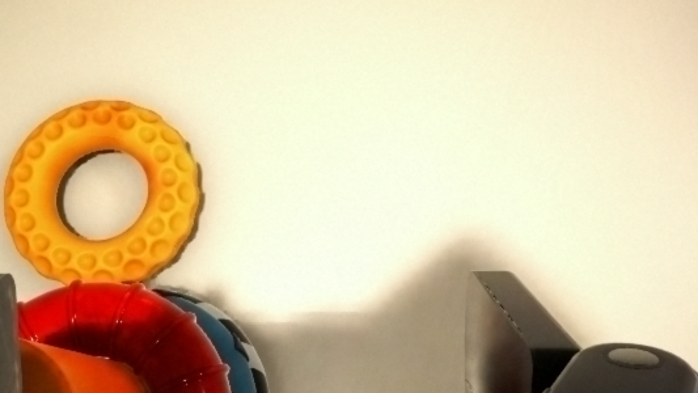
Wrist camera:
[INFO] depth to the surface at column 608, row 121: 411 mm.
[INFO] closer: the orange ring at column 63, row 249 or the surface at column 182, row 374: The surface at column 182, row 374.
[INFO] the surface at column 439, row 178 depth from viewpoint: 401 mm.
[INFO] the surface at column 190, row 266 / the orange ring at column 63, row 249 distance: 58 mm.
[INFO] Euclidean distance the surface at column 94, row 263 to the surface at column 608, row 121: 246 mm.
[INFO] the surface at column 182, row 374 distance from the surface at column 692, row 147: 268 mm.
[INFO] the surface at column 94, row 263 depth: 358 mm.
